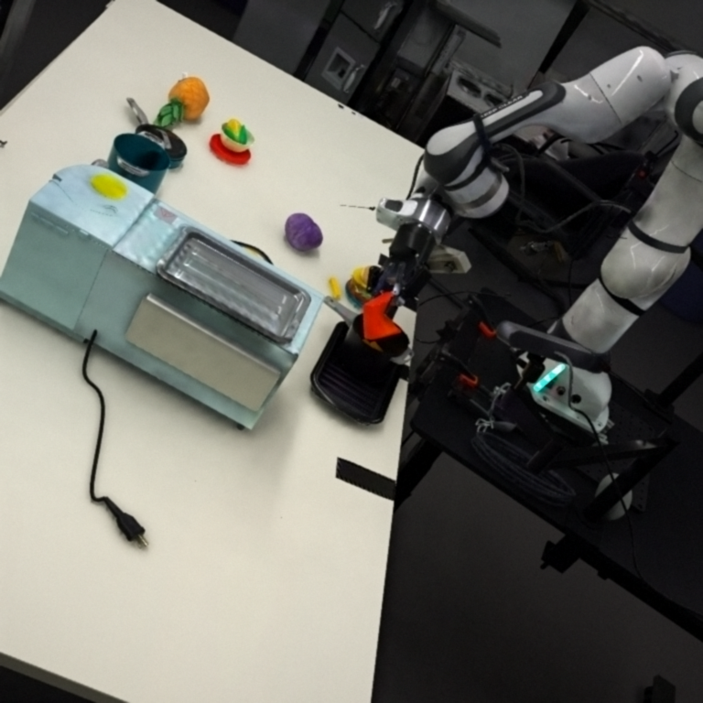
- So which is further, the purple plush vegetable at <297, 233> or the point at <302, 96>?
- The point at <302, 96>
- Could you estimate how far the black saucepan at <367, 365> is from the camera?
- 1.76 m
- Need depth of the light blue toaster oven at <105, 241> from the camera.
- 1.39 m
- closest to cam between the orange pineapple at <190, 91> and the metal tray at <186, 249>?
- The metal tray
